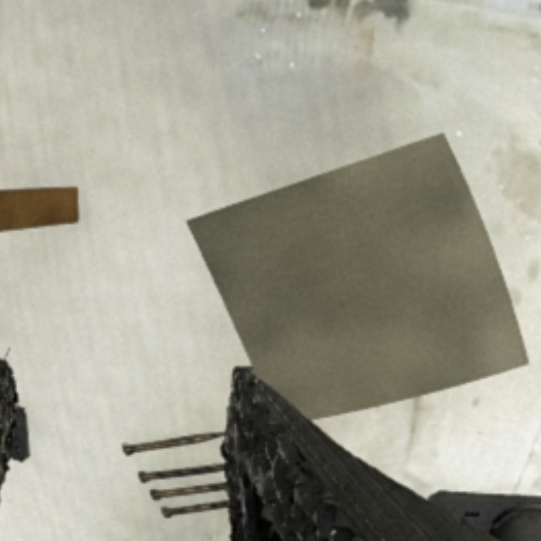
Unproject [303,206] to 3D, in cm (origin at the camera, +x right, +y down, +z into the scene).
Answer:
(2.2, -4.0, 32.0)

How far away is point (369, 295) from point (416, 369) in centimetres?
6.0

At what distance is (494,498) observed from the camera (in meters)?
0.399

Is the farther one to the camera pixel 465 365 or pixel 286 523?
pixel 465 365

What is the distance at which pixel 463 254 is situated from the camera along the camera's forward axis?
1.003 feet

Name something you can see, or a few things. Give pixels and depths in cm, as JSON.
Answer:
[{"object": "olive-grey box", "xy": [375, 260], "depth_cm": 31.7}]

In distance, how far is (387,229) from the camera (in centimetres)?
31.2

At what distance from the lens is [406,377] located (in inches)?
12.82

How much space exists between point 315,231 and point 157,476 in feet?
1.011

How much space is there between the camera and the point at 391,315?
0.321 m

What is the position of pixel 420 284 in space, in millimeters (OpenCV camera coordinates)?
(97, 10, 314)

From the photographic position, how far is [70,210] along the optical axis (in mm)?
424

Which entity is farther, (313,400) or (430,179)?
(313,400)

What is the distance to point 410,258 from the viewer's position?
313 mm

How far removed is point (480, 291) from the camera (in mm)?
307

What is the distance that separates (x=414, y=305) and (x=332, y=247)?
0.215 feet

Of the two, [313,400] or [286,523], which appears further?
[313,400]

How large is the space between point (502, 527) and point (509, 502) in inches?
0.89
